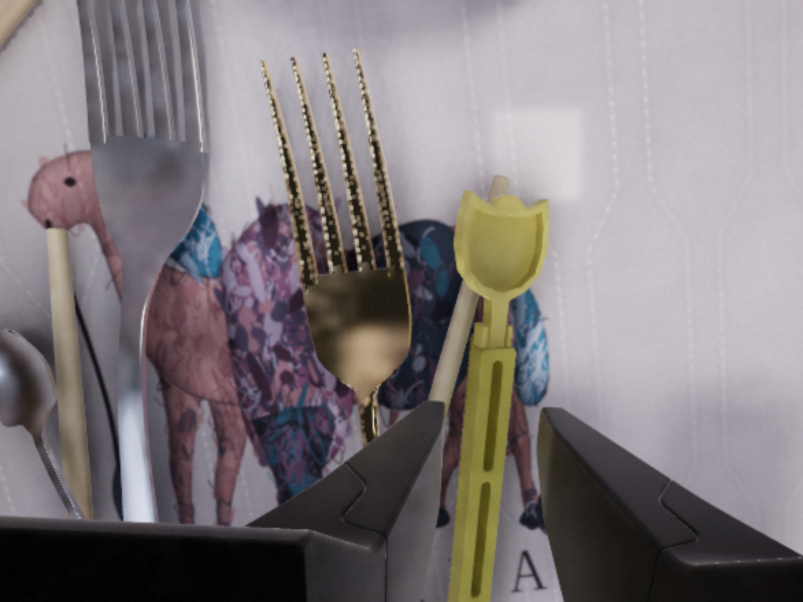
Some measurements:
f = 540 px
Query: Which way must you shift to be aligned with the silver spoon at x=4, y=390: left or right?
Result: Left
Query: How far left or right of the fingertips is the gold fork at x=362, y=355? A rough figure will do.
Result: Left 3 centimetres
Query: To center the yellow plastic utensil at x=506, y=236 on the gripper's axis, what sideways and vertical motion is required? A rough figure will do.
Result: Right 0 centimetres, up 3 centimetres
